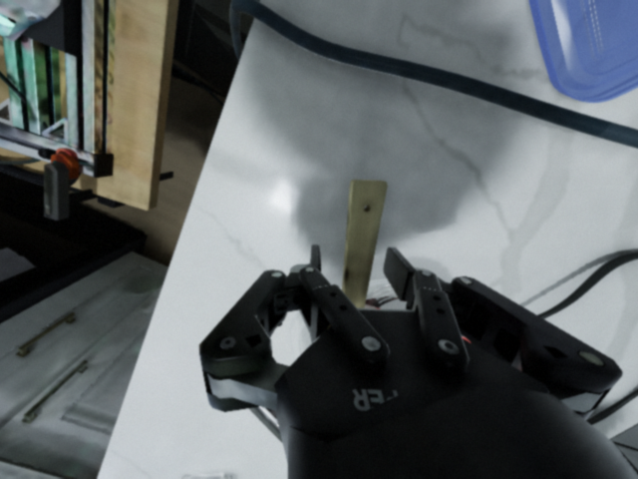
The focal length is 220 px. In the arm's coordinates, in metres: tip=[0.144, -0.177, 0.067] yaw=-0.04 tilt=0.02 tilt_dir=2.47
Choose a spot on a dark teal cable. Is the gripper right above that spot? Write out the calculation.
Dark teal cable: pixel (467, 88)
Going straight down, the gripper lands at: (349, 253)
Gap right in the picture: about 0.060 m
Gap up in the picture: about 0.112 m
Picture right, in the arm's axes = (cos(yaw), sin(yaw)) = (cos(-0.04), sin(-0.04)) = (0.999, -0.040)
Picture up, in the arm's axes = (-sin(yaw), cos(yaw)) = (0.040, 0.999)
Move = gap right * picture right + gap up * picture up = 0.060 * (0.999, -0.040) + 0.112 * (0.040, 0.999) = (0.064, 0.109) m
New position = tip + move = (0.144, -0.177) + (0.064, 0.109) = (0.208, -0.068) m
Length of the move = sqrt(0.064^2 + 0.109^2) = 0.126 m
Lined up (within 0.02 m)? 0.126 >= 0.02, so no
